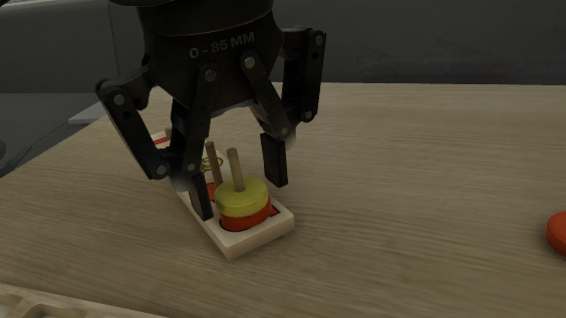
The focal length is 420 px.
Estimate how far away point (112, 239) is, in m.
0.319
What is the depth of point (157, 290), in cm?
26.5
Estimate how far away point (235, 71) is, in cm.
24.2
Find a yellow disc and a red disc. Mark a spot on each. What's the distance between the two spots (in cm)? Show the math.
Yellow disc: at (256, 187), depth ~ 28.7 cm
Red disc: at (246, 221), depth ~ 27.9 cm
Offset in the image plane ~ 2.3 cm
Depth offset = 28.7 - 27.9 = 0.8 cm
Total distance = sqrt(offset in the image plane**2 + depth offset**2) = sqrt(2.3**2 + 0.8**2) = 2.4 cm
